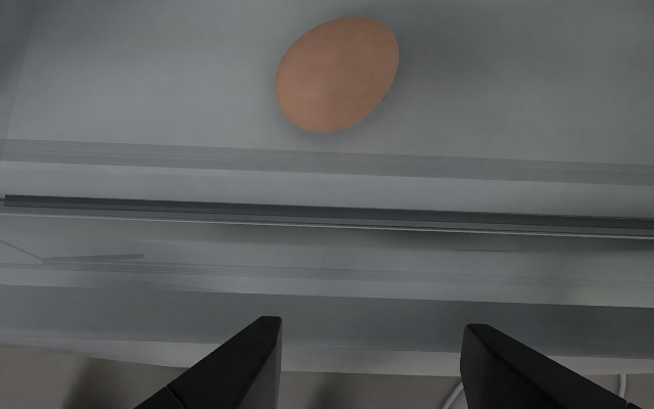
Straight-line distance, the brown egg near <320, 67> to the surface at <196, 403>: 0.17 metres.
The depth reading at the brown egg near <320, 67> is 0.21 metres.
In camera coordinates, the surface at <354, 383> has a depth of 0.90 metres.
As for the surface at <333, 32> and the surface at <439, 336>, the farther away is the surface at <439, 336>.
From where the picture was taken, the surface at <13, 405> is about 0.87 metres away.
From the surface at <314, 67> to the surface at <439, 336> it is 0.15 metres.
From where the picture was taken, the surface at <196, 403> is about 0.07 metres away.
